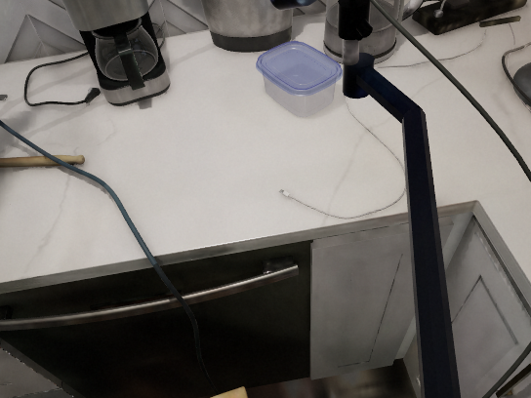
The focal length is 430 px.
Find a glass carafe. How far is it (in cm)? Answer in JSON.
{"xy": [139, 49], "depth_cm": 85.2}
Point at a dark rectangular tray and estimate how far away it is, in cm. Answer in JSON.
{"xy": [458, 8], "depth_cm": 96.9}
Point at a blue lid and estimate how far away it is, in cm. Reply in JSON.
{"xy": [309, 64], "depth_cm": 82.9}
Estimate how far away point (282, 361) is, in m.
1.157
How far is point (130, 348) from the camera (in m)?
0.953
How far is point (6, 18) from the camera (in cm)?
97.9
